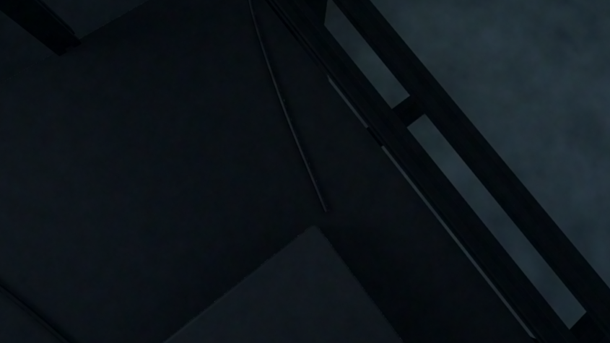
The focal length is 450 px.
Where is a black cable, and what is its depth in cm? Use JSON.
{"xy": [305, 159], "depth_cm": 55.3}
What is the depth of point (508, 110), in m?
1.417
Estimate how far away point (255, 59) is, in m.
0.587
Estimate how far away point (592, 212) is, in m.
1.362
